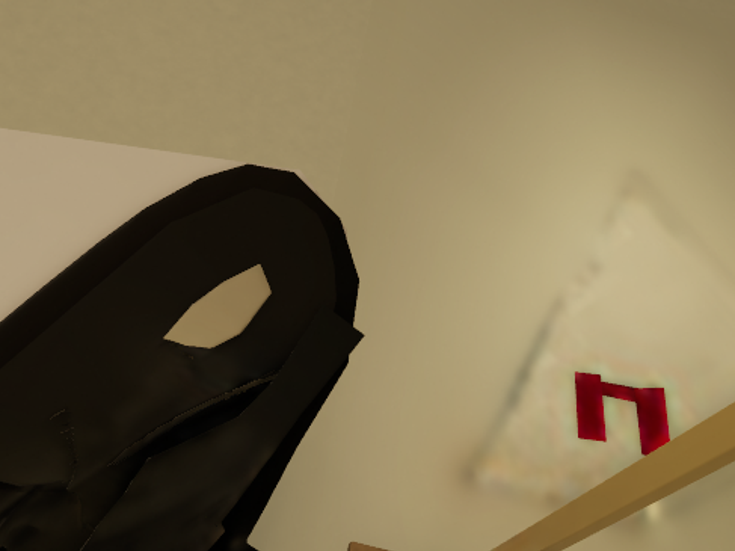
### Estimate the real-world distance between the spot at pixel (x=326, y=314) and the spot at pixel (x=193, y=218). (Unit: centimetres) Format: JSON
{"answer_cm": 15.8}

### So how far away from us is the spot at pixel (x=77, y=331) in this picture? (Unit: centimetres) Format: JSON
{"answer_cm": 73.9}

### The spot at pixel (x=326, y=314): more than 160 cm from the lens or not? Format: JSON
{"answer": false}

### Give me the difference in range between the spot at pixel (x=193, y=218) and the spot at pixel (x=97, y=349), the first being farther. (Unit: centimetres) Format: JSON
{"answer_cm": 11.7}

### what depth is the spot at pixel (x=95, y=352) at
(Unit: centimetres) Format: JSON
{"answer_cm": 73.3}

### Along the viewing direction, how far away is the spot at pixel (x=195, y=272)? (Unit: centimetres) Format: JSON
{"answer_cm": 81.6}

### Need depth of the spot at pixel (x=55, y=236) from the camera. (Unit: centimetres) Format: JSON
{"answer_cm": 84.1}

